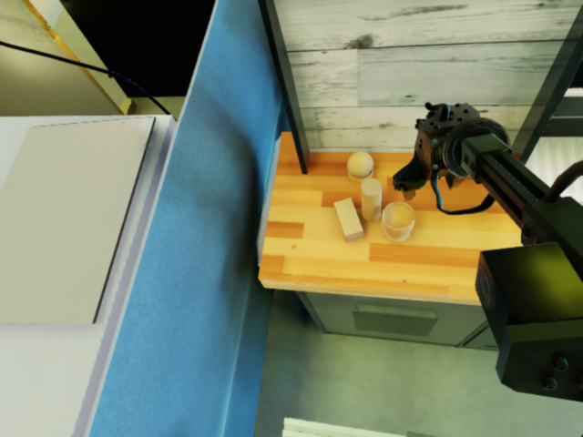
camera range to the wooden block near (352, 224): 63.4 centimetres
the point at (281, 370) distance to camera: 110.9 centimetres
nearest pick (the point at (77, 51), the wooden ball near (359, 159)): the wooden ball near (359, 159)
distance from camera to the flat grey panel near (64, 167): 59.1 centimetres
